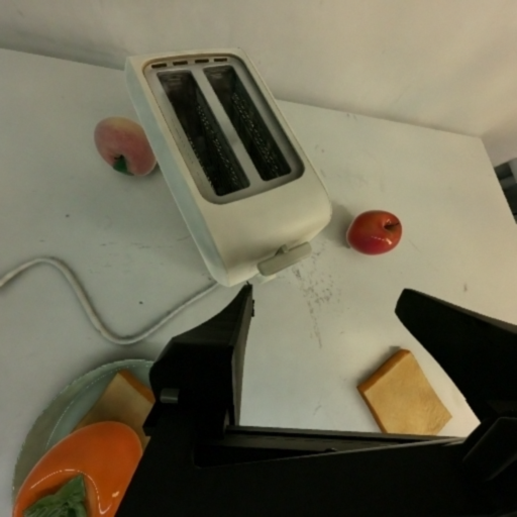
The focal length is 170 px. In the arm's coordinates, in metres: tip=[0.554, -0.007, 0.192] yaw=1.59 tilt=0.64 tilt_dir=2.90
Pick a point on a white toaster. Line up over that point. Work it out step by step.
White toaster: at (212, 118)
Where the gripper would land: (269, 298)
Gap right in the image: about -0.095 m
Gap up in the image: about 0.165 m
Image right, in the arm's axes = (cos(yaw), sin(yaw)) = (cos(1.59), sin(1.59)) = (-0.019, 1.000)
Image up, in the arm's axes = (-sin(yaw), cos(yaw)) = (-1.000, -0.019)
Move = gap right * image right + gap up * image up = -0.095 * (-0.019, 1.000) + 0.165 * (-1.000, -0.019) = (-0.163, -0.098) m
Target = tip + move = (0.554, -0.007) + (-0.163, -0.098) = (0.391, -0.105) m
Distance to move = sqrt((-0.163)^2 + (-0.098)^2) = 0.190 m
Lined up before moving (within 0.02 m)? 0.190 >= 0.02, so no
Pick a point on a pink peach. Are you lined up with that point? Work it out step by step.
Pink peach: at (119, 134)
Where the gripper would land: (269, 298)
Gap right in the image: about -0.228 m
Gap up in the image: about 0.205 m
Image right, in the arm's axes = (cos(yaw), sin(yaw)) = (cos(1.59), sin(1.59)) = (-0.019, 1.000)
Image up, in the arm's axes = (-sin(yaw), cos(yaw)) = (-1.000, -0.019)
Move = gap right * image right + gap up * image up = -0.228 * (-0.019, 1.000) + 0.205 * (-1.000, -0.019) = (-0.201, -0.232) m
Target = tip + move = (0.554, -0.007) + (-0.201, -0.232) = (0.353, -0.239) m
Distance to move = sqrt((-0.201)^2 + (-0.232)^2) = 0.307 m
Lined up (within 0.02 m)? 0.307 >= 0.02, so no
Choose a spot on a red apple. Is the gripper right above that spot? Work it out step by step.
Red apple: at (379, 230)
Where the gripper would land: (269, 298)
Gap right in the image: about 0.157 m
Gap up in the image: about 0.108 m
Image right, in the arm's axes = (cos(yaw), sin(yaw)) = (cos(1.59), sin(1.59)) = (-0.019, 1.000)
Image up, in the arm's axes = (-sin(yaw), cos(yaw)) = (-1.000, -0.019)
Move = gap right * image right + gap up * image up = 0.157 * (-0.019, 1.000) + 0.108 * (-1.000, -0.019) = (-0.111, 0.155) m
Target = tip + move = (0.554, -0.007) + (-0.111, 0.155) = (0.443, 0.148) m
Distance to move = sqrt((-0.111)^2 + 0.155^2) = 0.191 m
Lined up (within 0.02 m)? 0.191 >= 0.02, so no
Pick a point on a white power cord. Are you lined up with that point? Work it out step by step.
White power cord: at (105, 332)
Where the gripper would land: (269, 298)
Gap right in the image: about -0.227 m
Gap up in the image: about -0.054 m
Image right, in the arm's axes = (cos(yaw), sin(yaw)) = (cos(1.59), sin(1.59)) = (-0.019, 1.000)
Image up, in the arm's axes = (-sin(yaw), cos(yaw)) = (-1.000, -0.019)
Move = gap right * image right + gap up * image up = -0.227 * (-0.019, 1.000) + (-0.054) * (-1.000, -0.019) = (0.058, -0.226) m
Target = tip + move = (0.554, -0.007) + (0.058, -0.226) = (0.612, -0.233) m
Distance to move = sqrt(0.058^2 + (-0.226)^2) = 0.233 m
Lined up (within 0.02 m)? 0.233 >= 0.02, so no
